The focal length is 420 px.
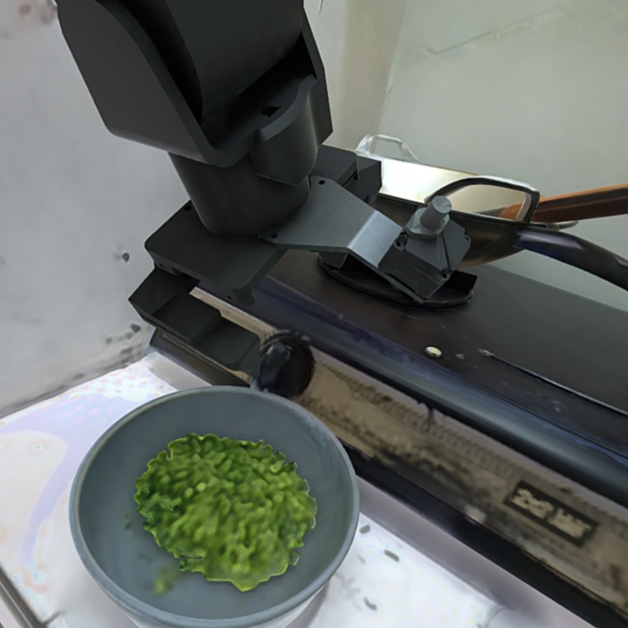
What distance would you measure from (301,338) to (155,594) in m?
0.192

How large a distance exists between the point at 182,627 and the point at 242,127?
203 mm

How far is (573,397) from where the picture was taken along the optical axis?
12.16 inches

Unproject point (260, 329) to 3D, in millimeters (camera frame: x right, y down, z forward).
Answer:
(-46, 13, 359)

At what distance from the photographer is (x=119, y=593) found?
181mm

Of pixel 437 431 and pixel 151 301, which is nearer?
pixel 151 301

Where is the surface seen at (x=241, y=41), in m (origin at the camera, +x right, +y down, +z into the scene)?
(-0.023, -0.087, 0.133)

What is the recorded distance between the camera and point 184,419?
12.25 inches

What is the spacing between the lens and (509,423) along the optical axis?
0.279 m

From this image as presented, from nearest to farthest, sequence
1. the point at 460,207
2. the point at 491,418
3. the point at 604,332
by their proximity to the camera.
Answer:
the point at 491,418 → the point at 604,332 → the point at 460,207

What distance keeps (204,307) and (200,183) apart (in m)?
0.059

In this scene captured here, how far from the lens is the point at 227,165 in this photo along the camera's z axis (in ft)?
0.487

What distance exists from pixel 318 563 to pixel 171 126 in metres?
0.259

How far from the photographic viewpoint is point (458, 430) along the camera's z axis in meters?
0.288

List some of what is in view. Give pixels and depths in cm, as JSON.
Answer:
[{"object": "chopped greens", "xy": [189, 493], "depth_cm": 27.9}, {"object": "black grill pan", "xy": [606, 265], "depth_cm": 29.2}]

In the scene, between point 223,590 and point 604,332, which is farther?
point 604,332

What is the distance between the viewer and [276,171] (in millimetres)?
164

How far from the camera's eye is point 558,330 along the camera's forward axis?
16.35 inches
